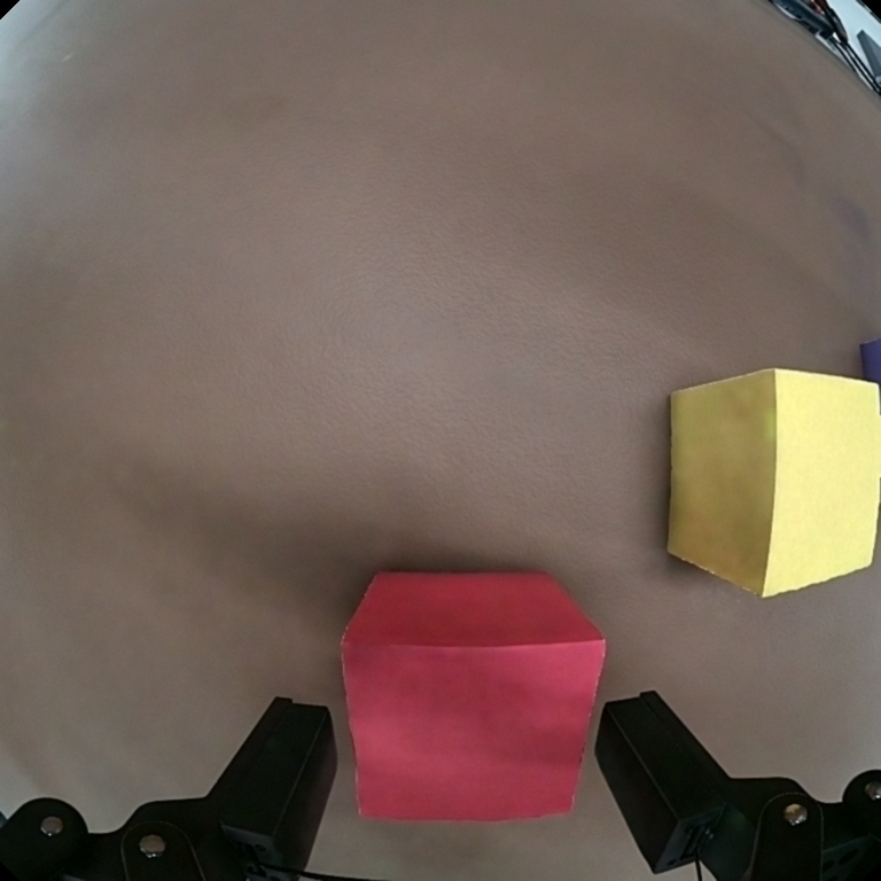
Prompt: I need the distance between the fingertips and point x=664, y=508. Give it in m. Leave out the unit.
Response: 0.102

Prompt: If we only count the gripper's forward direction, how far is point x=512, y=586 from the fingertips? Give it in m. Leave out the unit.
Response: 0.024

Prompt: From the fingertips, how far forward (along the gripper axis) is point x=668, y=343? Give it in m. Leave out the unit.
Response: 0.041

Prompt: The gripper needs to line up with point x=668, y=343; what side-to-side move does that take? Give it in m.
Response: right: 0.081

Prompt: how much to nudge the hand left or right for point x=512, y=586
Give it in m.
Response: right: 0.015

